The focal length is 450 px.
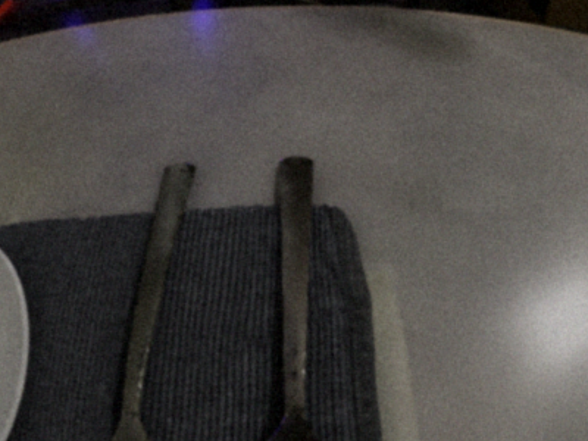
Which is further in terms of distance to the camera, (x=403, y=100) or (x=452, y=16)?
(x=452, y=16)

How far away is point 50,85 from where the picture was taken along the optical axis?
27.2 cm

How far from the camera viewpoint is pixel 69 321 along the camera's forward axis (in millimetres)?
169

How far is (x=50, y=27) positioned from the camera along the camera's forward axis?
371 millimetres

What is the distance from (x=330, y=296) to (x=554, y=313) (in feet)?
0.32

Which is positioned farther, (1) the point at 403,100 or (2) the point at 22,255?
(1) the point at 403,100

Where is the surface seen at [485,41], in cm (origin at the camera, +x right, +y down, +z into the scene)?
(13.9, -13.2, 29.3)

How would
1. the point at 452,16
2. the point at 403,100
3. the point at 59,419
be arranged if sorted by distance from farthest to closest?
the point at 452,16 > the point at 403,100 > the point at 59,419

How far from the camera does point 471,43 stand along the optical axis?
0.29 meters

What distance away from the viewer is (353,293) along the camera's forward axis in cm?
17.4

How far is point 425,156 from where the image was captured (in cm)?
22.2

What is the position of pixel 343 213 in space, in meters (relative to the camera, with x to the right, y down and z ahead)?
(0.022, -0.003, 0.197)

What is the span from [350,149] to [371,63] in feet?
0.26

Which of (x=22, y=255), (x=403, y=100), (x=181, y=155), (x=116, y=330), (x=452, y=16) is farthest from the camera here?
(x=452, y=16)

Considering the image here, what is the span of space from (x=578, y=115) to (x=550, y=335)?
0.16m

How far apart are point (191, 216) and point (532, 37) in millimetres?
293

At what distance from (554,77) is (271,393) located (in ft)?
0.91

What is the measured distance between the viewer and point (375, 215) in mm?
200

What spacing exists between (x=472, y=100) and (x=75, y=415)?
0.26m

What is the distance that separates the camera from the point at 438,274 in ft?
0.60

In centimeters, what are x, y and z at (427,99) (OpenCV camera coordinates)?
(7.7, -7.1, 25.0)

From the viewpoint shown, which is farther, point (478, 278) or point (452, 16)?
point (452, 16)

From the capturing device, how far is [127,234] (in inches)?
7.64
